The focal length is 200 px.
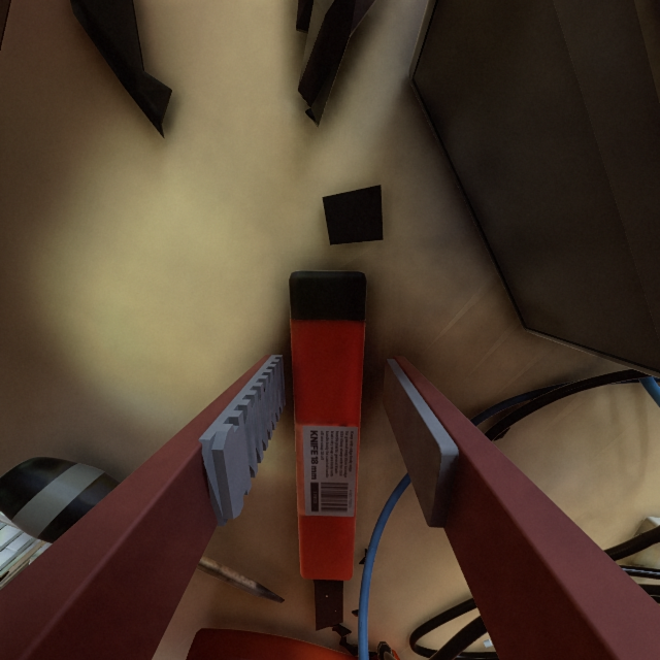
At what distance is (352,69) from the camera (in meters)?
0.06

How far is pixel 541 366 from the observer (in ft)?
0.28

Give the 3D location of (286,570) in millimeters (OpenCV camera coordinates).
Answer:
(-25, 139, 118)

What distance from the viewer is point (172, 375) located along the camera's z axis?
9.0 cm

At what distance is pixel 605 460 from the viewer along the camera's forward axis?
94 millimetres

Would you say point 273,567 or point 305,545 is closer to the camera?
point 305,545

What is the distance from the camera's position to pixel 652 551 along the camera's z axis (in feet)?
0.32

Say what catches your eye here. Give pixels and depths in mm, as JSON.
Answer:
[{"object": "small black tape square", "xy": [360, 226], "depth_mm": 71}, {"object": "black wire", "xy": [419, 631], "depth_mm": 123}, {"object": "red utility knife", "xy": [333, 312], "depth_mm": 65}, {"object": "black tape strip", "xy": [104, 32], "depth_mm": 60}]

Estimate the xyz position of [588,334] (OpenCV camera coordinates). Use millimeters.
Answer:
(72, 1, 57)

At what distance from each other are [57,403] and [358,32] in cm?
18.6

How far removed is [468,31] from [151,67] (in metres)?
0.09

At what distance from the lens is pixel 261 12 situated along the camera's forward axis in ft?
0.20

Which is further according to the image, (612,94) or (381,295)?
(381,295)

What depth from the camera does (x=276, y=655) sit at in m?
0.12

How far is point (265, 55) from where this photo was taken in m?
0.06

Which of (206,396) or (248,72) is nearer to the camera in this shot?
(248,72)

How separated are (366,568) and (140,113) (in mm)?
172

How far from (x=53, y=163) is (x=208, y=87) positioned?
0.202 ft
